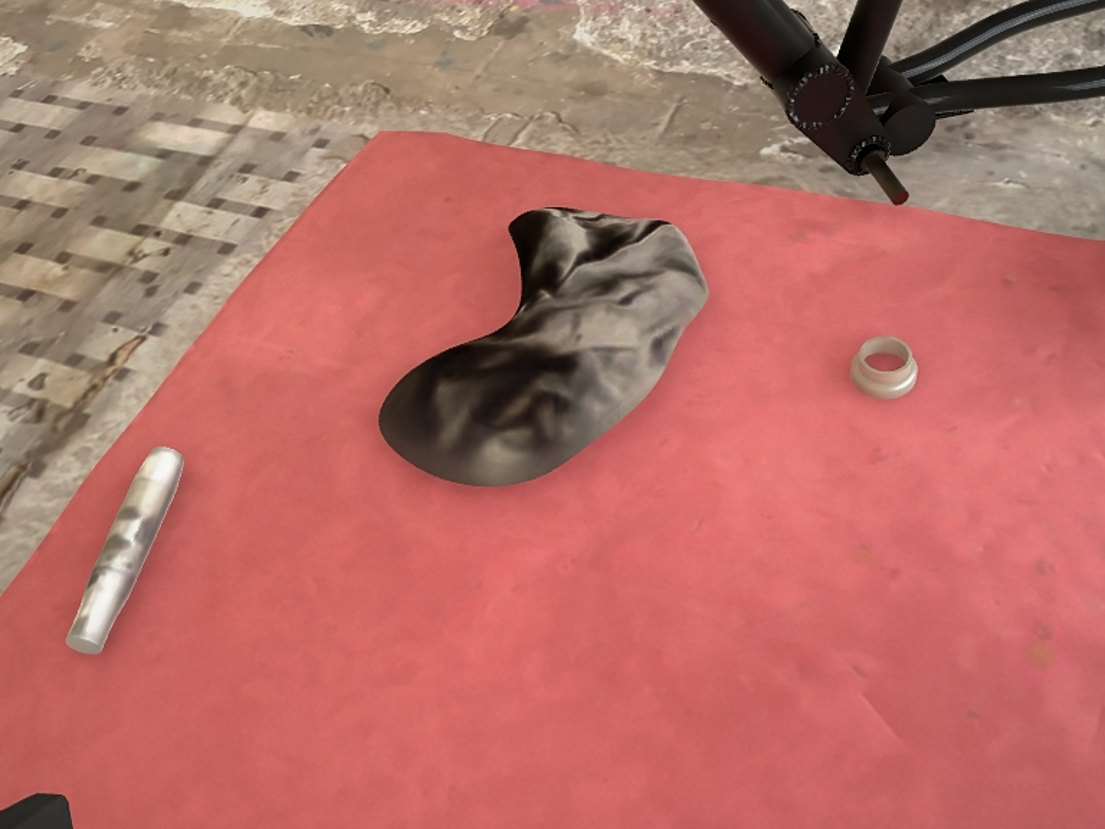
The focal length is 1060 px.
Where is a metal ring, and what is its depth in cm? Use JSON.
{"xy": [902, 379], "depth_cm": 62.0}
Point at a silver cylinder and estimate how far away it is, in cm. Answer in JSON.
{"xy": [112, 574], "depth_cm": 60.6}
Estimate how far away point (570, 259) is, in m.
0.679
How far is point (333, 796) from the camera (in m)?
0.528
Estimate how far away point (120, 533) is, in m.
0.621
